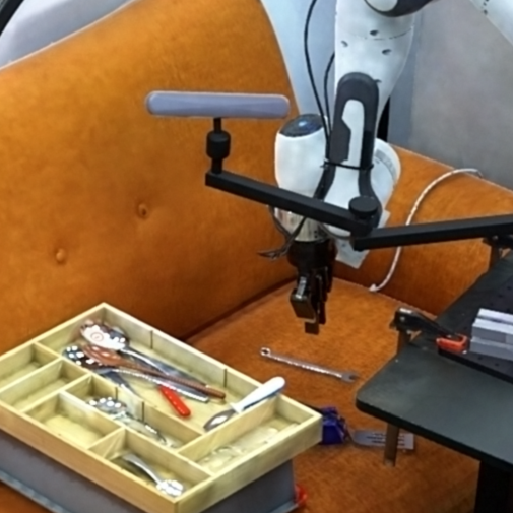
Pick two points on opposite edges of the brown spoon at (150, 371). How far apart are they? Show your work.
Actual span ~ 23.2 cm
Edges: (82, 348), (225, 396)
Span in the image = sqrt((225 - 82)**2 + (396 - 348)**2) = 151 px
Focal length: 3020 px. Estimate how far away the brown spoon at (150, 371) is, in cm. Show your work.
Depth = focal length * actual span / span in the image = 3020 * 23.2 / 151 = 464.0 cm
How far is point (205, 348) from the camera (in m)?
4.73
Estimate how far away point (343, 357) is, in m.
4.69
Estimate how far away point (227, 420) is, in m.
4.33
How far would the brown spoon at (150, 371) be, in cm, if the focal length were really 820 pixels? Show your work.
Depth = focal length * actual span / span in the image = 820 * 23.2 / 151 = 126.0 cm
